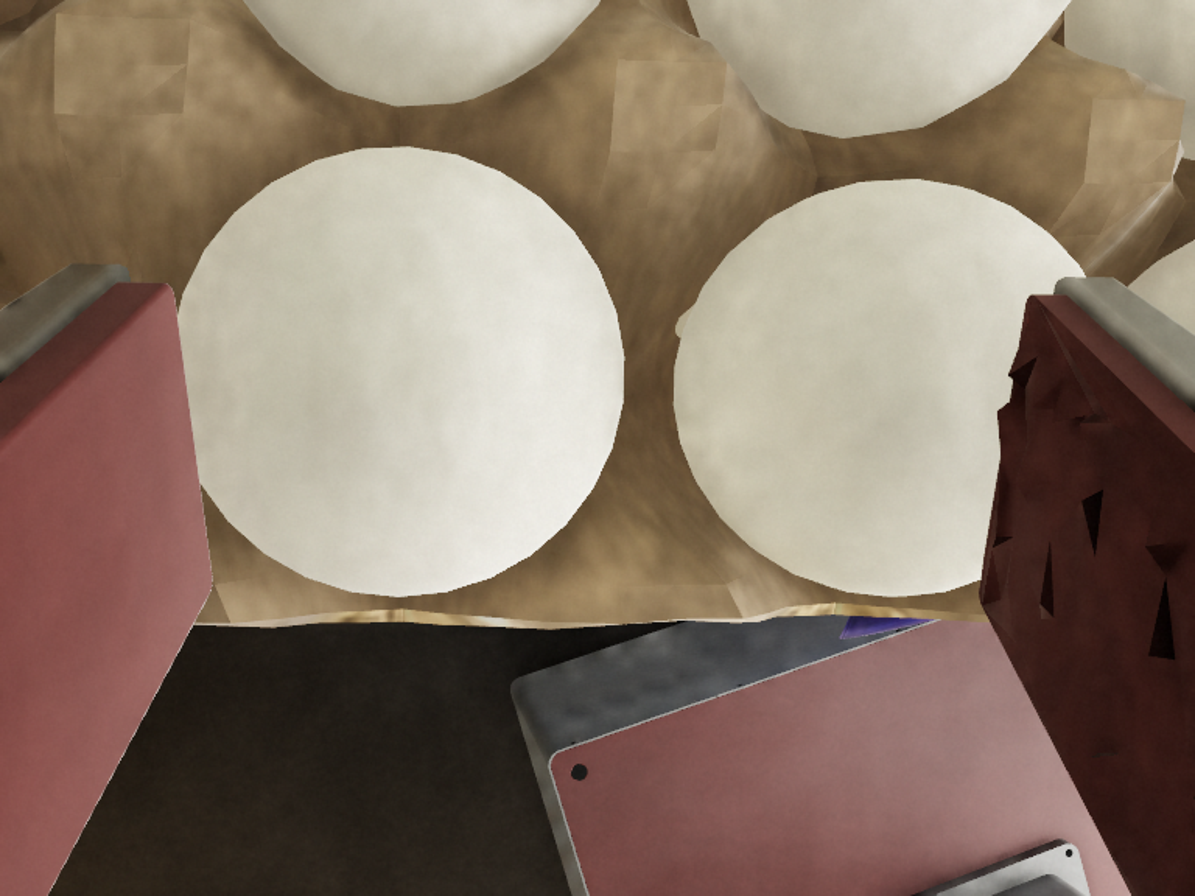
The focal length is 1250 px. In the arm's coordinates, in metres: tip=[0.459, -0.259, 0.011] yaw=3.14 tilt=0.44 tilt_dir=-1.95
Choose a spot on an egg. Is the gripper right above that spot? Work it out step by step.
Egg: pixel (357, 375)
Going straight down, the gripper lands at: (540, 438)
Error right in the picture ≈ -0.014 m
Error up in the picture ≈ 0.005 m
Picture right, in the arm's axes = (cos(yaw), sin(yaw)) = (cos(3.14), sin(3.14)) = (-1.000, 0.002)
Picture up, in the arm's axes = (-sin(yaw), cos(yaw)) = (-0.002, -1.000)
Move = error right × picture right + error up × picture up = -0.014 × (-1.000, 0.002) + 0.005 × (-0.002, -1.000) = (0.014, -0.005) m
New position = tip + move = (0.459, -0.259) + (0.014, -0.005) = (0.473, -0.264) m
Length of the move = √(0.014² + (-0.005)²) = 0.015 m
Lined up (within 0.02 m)? 0.015 < 0.02, so yes
